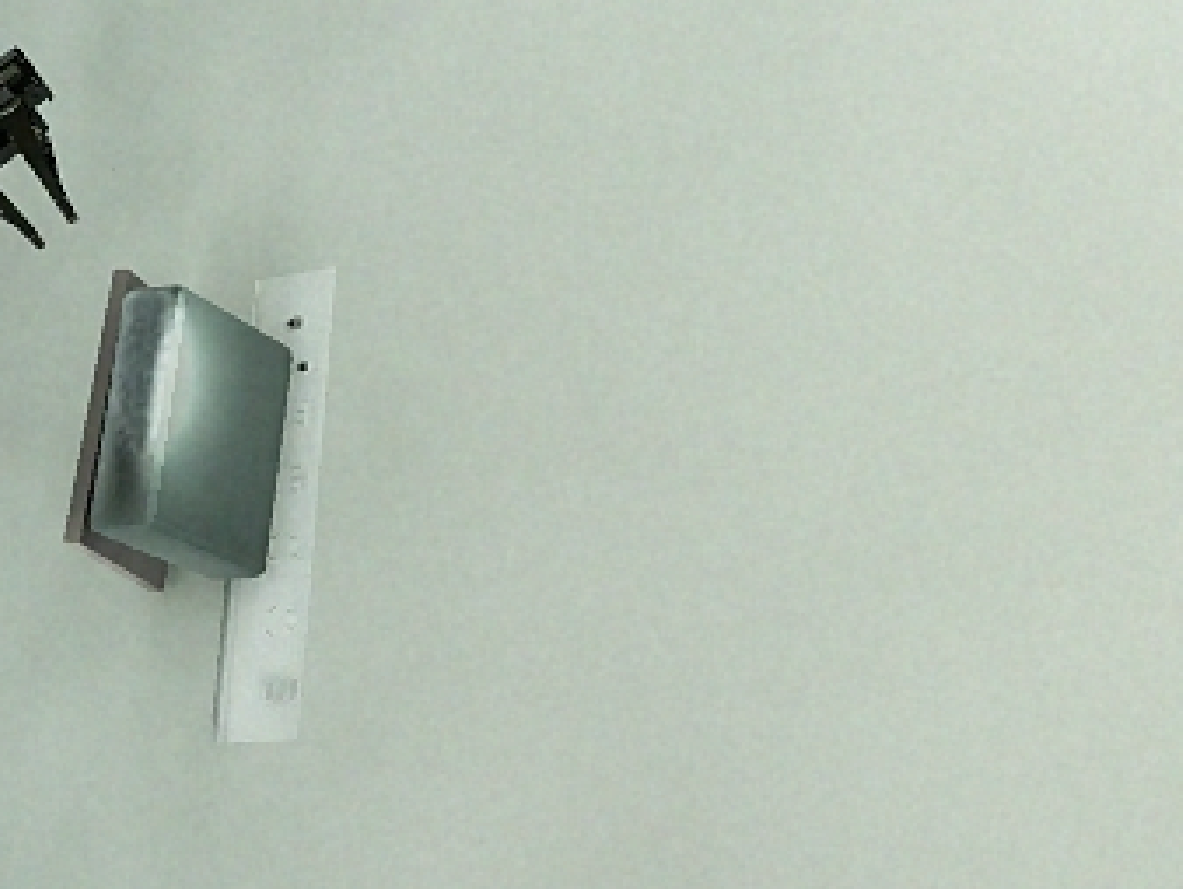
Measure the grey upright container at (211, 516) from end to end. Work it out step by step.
Actual size ≈ 16.0 cm
Opposite edges: (174, 562), (214, 305)
Size in pixels = √((214 − 174)² + (562 − 305)²) = 260 px
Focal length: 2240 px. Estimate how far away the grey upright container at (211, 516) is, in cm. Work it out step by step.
Depth = focal length × actual size ÷ size in pixels = 2240 × 16.0 ÷ 260 = 137.8 cm
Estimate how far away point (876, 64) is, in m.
1.317
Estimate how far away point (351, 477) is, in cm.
141.1
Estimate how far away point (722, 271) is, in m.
1.323
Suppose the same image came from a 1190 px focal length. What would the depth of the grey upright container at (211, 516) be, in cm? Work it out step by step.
Depth = focal length × actual size ÷ size in pixels = 1190 × 16.0 ÷ 260 = 73.2 cm
